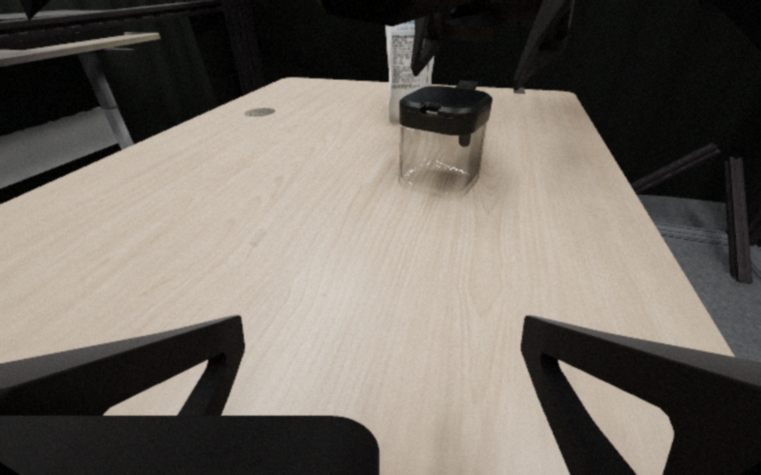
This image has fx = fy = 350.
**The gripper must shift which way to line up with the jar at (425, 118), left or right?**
right

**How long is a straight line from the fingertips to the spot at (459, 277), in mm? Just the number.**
141

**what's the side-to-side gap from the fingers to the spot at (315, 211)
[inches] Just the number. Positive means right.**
-2.4

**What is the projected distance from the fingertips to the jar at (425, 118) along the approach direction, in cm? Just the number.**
21.0

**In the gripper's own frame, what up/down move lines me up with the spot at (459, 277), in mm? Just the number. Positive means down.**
33

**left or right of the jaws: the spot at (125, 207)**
left

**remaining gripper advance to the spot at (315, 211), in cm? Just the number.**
21.2

